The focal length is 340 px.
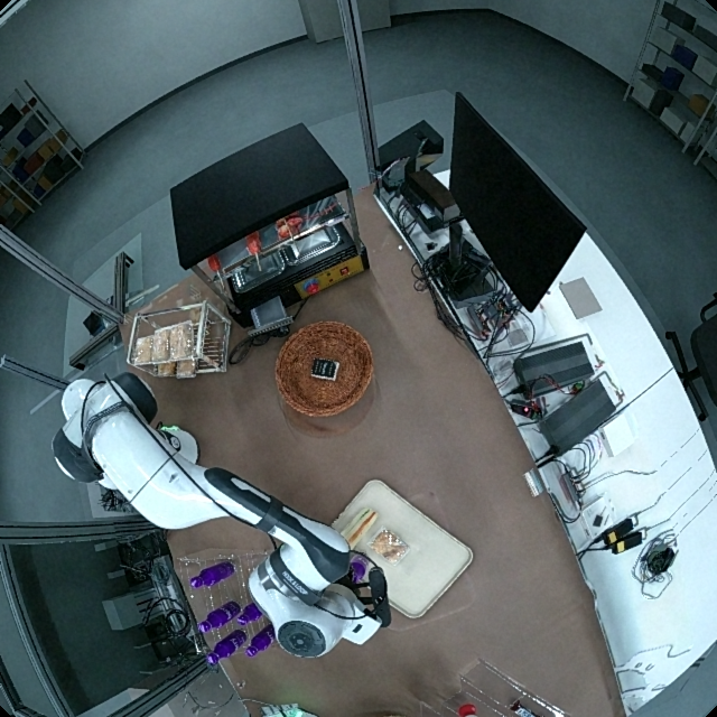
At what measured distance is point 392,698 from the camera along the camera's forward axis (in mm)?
688

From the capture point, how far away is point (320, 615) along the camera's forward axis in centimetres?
39.0

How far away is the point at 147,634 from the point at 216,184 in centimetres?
179.6

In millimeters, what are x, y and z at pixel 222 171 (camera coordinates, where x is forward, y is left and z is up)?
(850, 398, 545)

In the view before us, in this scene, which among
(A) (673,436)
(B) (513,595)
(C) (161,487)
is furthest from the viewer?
(A) (673,436)

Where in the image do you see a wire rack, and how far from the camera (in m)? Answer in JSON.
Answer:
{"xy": [215, 309], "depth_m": 1.061}

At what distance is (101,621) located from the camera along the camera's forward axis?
79.5 centimetres

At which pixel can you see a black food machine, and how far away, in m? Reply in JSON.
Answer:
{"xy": [285, 171], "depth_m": 0.803}

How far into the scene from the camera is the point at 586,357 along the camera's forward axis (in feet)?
3.000

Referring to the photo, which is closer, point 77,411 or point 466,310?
point 77,411

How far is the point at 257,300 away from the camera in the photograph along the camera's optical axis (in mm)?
1048

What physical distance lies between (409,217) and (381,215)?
0.107 metres

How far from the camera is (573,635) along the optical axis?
672mm

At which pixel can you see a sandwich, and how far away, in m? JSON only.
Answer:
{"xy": [353, 532], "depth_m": 0.821}

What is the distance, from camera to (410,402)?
996 millimetres

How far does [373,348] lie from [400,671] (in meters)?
1.029

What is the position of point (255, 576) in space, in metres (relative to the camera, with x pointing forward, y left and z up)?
(0.439, 0.157, -0.335)

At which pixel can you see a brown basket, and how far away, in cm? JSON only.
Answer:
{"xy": [360, 351], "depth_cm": 103.4}

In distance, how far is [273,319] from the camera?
1118 mm

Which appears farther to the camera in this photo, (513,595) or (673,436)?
(673,436)

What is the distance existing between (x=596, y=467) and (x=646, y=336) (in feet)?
1.760
